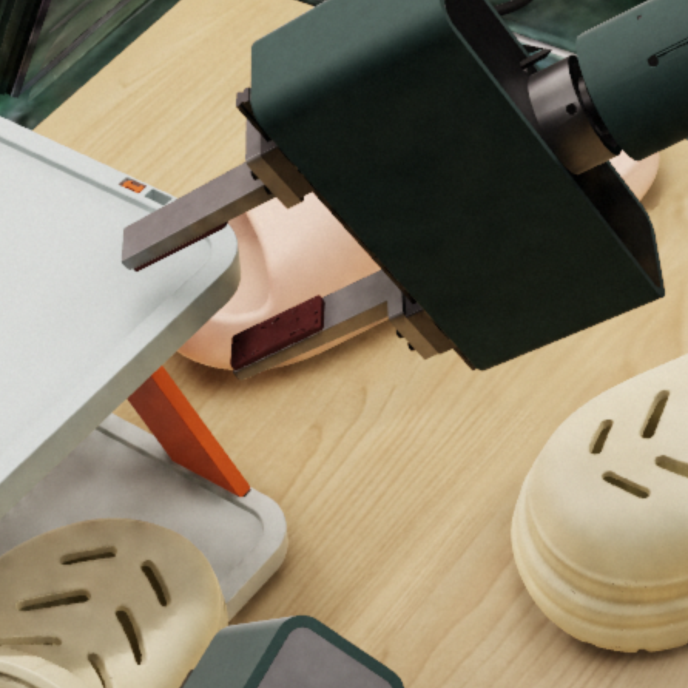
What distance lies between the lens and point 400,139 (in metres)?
0.716

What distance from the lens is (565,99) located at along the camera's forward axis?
72.1 cm

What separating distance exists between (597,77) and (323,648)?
0.675 ft

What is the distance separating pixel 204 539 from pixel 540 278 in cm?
22.9

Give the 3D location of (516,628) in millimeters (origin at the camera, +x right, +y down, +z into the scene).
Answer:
(69, 115, 889)

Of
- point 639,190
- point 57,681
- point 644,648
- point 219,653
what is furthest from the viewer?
point 639,190

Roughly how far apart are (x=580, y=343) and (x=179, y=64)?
298mm

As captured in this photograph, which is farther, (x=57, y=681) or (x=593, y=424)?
(x=593, y=424)

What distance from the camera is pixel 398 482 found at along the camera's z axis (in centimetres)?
94.9

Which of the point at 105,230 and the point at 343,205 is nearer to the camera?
the point at 343,205

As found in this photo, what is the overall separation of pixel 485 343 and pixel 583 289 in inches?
1.69

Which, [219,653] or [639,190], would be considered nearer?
[219,653]

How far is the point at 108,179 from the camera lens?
837 millimetres

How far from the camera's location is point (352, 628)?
897mm

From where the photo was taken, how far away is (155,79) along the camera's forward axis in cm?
116.0

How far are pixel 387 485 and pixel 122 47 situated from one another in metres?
1.345

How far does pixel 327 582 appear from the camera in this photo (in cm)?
91.5

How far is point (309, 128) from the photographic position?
0.713 meters

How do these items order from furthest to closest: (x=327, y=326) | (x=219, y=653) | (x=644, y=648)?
1. (x=644, y=648)
2. (x=327, y=326)
3. (x=219, y=653)

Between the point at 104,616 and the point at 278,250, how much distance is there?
0.737 ft

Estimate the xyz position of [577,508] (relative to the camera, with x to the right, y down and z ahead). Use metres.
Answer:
(0.089, 0.063, 0.843)

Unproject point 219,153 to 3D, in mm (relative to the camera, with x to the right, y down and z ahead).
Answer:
(-63, -97, 1113)

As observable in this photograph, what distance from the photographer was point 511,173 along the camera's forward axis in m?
0.727
